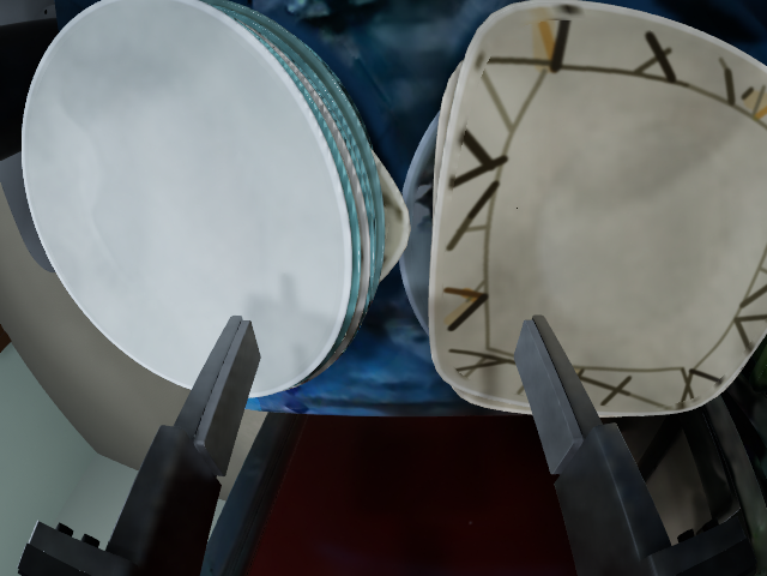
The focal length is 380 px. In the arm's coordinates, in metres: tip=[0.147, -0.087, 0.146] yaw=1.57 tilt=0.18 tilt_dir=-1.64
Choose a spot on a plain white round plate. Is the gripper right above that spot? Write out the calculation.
Plain white round plate: at (225, 174)
Going straight down, the gripper lands at: (414, 236)
Error right in the image ≈ -0.079 m
Error up in the image ≈ 0.040 m
Image right, in the arm's axes = (cos(yaw), sin(yaw)) = (cos(1.57), sin(1.57)) = (0.001, 1.000)
Image up, in the arm's axes = (-sin(yaw), cos(yaw)) = (-1.000, 0.001)
Move = error right · image right + error up · image up = -0.079 · (0.001, 1.000) + 0.040 · (-1.000, 0.001) = (-0.040, -0.079) m
New position = tip + move = (0.147, -0.087) + (-0.040, -0.079) = (0.107, -0.166) m
Length of the move = √((-0.040)² + (-0.079)²) = 0.089 m
Lined up (within 0.02 m)? 0.089 ≥ 0.02, so no
